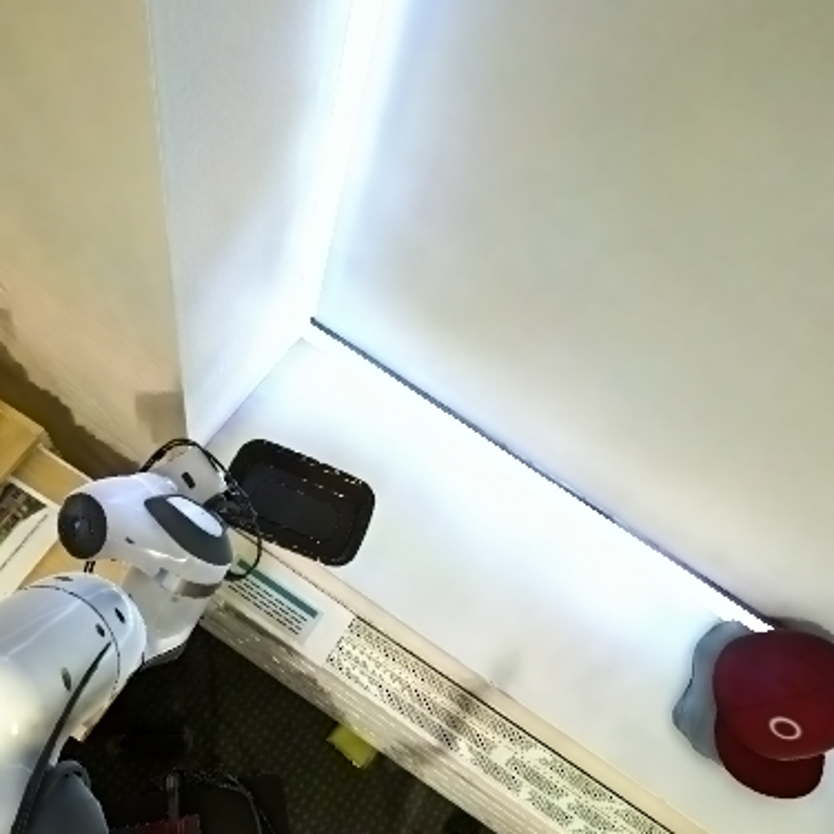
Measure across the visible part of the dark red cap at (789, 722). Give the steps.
Actual size ≈ 28.2 cm
Edge pixels: (789, 630), (789, 798)
Size in pixels = 798 − 630 = 168 px
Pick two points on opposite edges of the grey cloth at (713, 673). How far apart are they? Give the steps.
Actual size ≈ 24.1 cm
Edge pixels: (694, 751), (726, 621)
Size in pixels = √((726 − 694)² + (751 − 621)²) = 134 px
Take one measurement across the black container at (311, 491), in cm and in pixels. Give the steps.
Actual size ≈ 14.1 cm
Edge pixels: (278, 545), (314, 459)
Size in pixels = √((314 − 278)² + (545 − 459)²) = 93 px
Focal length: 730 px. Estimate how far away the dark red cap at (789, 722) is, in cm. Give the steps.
Depth = focal length × actual size / size in pixels = 730 × 28.2 / 168 = 122.5 cm
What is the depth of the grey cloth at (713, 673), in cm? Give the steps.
Depth = focal length × actual size / size in pixels = 730 × 24.1 / 134 = 131.3 cm
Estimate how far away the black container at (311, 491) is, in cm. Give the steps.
Depth = focal length × actual size / size in pixels = 730 × 14.1 / 93 = 110.7 cm
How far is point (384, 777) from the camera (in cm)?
190.3
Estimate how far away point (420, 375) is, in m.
1.29
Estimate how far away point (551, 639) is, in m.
1.26
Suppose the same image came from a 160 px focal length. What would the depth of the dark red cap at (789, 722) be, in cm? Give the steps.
Depth = focal length × actual size / size in pixels = 160 × 28.2 / 168 = 26.9 cm
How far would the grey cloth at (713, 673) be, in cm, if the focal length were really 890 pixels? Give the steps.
Depth = focal length × actual size / size in pixels = 890 × 24.1 / 134 = 160.1 cm
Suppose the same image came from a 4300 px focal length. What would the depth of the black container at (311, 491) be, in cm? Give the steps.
Depth = focal length × actual size / size in pixels = 4300 × 14.1 / 93 = 651.9 cm
